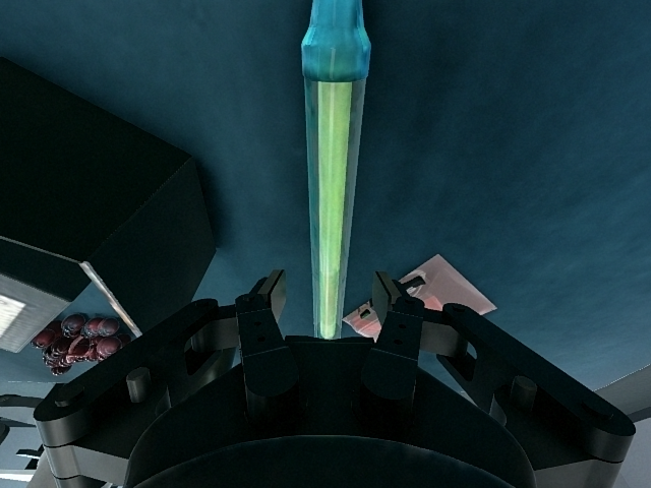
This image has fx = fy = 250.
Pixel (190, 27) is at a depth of 4.7 in.
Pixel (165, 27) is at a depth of 4.7 in.
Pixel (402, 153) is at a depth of 6.2 in.
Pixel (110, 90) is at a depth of 5.4 in.
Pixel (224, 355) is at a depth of 11.5 in.
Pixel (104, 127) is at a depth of 5.3 in.
